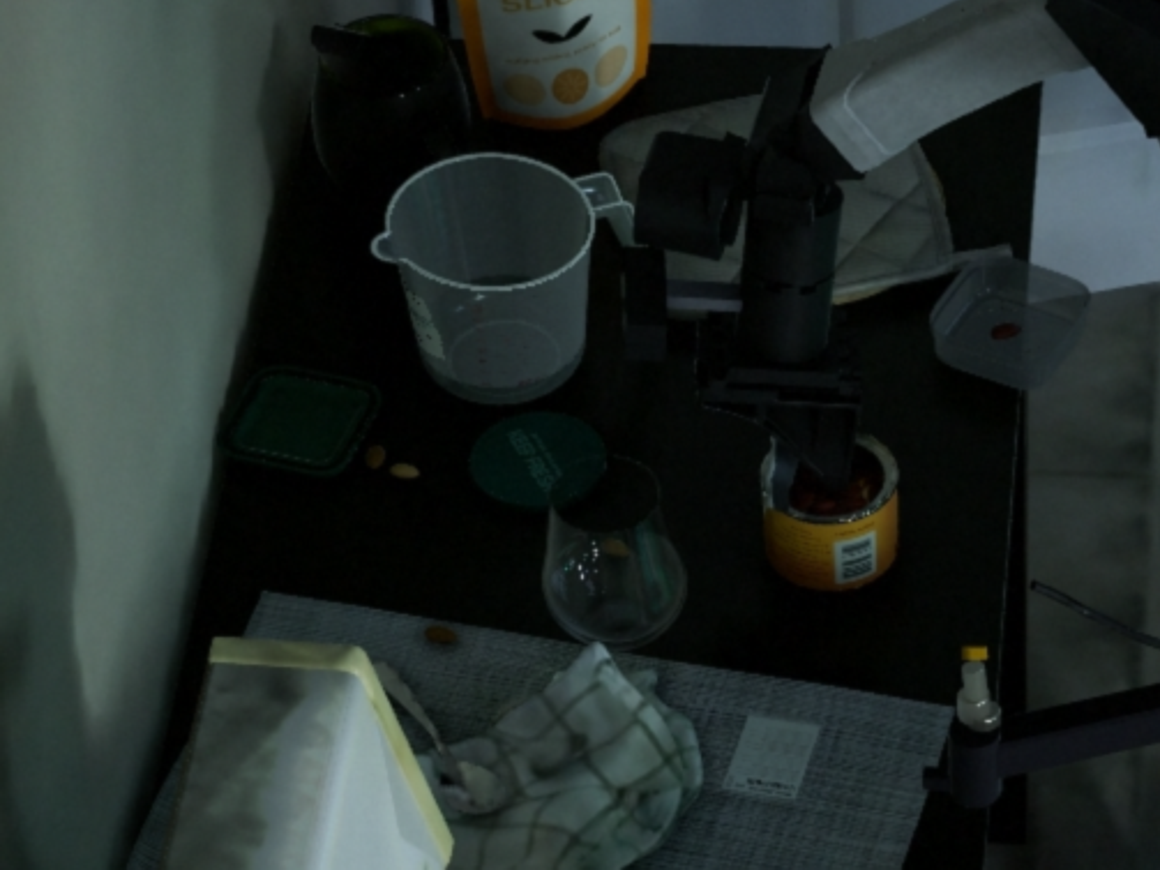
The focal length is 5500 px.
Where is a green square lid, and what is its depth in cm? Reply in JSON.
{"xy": [291, 430], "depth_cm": 353.2}
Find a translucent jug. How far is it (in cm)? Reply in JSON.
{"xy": [462, 236], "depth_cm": 358.0}
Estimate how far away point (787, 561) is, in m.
3.41
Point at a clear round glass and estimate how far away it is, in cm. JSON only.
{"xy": [589, 585], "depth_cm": 332.4}
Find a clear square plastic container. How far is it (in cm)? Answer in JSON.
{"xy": [1022, 358], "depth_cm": 356.9}
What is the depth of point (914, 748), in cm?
331.6
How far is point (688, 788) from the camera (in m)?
3.28
